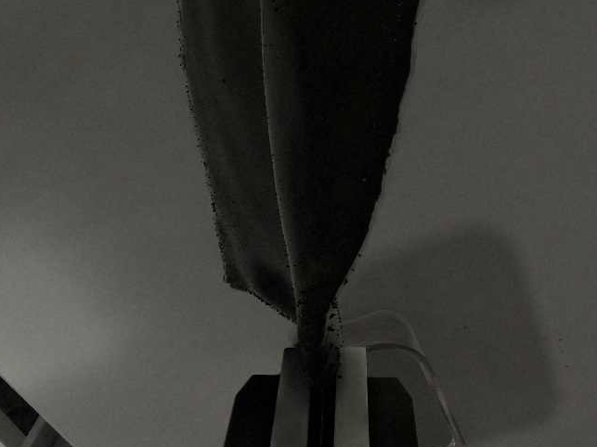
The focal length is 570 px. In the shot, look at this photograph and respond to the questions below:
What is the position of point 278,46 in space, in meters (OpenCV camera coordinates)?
(-0.003, -0.025, 0.081)

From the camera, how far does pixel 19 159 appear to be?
1.094 ft

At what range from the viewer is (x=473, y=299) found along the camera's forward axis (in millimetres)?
356

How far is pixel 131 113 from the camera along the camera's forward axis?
1.034 ft

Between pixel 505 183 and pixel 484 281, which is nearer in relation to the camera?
pixel 505 183

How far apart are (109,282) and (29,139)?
98mm

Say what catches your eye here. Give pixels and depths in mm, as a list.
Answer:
- dark cloth (326,149): 74 mm

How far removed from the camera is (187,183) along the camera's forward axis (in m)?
0.33

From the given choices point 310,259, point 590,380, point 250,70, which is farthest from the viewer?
point 590,380

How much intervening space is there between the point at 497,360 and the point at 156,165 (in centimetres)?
25.6

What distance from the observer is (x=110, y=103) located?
1.028 ft

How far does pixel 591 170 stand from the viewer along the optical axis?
30.8cm

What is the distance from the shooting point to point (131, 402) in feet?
1.38

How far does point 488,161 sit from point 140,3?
19.9 centimetres

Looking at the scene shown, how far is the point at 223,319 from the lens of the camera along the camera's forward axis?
37.8cm

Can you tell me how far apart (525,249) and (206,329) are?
0.21 metres

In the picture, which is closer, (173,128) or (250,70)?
(250,70)

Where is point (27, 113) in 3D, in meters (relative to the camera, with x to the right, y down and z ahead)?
(-0.144, -0.059, 0.320)
